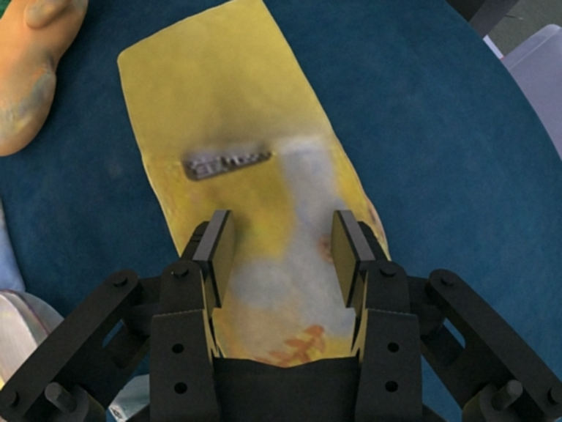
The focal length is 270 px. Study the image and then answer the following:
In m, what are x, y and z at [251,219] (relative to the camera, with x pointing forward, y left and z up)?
(0.122, 0.013, -0.004)

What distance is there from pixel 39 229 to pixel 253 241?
8.82 inches

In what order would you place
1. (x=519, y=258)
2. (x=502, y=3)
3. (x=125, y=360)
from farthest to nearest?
(x=502, y=3)
(x=519, y=258)
(x=125, y=360)

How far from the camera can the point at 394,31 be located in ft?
0.572

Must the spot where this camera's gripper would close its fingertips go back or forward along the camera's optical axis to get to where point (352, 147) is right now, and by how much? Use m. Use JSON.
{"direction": "forward", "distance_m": 0.057}

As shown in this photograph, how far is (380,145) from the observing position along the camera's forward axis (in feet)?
0.558

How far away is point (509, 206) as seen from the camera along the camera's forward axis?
0.162 m

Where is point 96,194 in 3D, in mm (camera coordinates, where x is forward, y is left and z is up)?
(179, 147, 13)

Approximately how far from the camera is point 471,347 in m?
0.051

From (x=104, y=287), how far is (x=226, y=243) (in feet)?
0.160

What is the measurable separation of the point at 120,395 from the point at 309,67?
27.0 cm

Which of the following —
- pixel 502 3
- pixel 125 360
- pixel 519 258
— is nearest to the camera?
pixel 125 360

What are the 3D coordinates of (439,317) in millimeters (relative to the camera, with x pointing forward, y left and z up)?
(67, -48, -32)

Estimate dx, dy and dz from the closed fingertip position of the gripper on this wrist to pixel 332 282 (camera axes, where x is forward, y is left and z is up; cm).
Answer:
(0.6, -2.3, -2.3)

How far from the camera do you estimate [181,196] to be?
0.417ft

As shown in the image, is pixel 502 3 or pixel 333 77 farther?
pixel 502 3

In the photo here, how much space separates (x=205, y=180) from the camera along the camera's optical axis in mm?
125

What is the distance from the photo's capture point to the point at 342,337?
0.381ft

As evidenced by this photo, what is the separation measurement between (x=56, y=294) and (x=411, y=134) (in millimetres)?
323

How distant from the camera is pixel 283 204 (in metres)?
0.121

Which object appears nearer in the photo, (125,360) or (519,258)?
(125,360)

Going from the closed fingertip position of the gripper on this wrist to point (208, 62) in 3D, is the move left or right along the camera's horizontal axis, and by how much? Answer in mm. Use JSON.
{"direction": "left", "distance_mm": 40}

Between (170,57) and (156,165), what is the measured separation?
6.5cm

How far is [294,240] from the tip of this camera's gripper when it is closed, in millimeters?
9

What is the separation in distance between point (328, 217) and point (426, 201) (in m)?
0.092

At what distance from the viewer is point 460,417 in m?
0.153

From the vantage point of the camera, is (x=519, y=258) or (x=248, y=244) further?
(x=519, y=258)
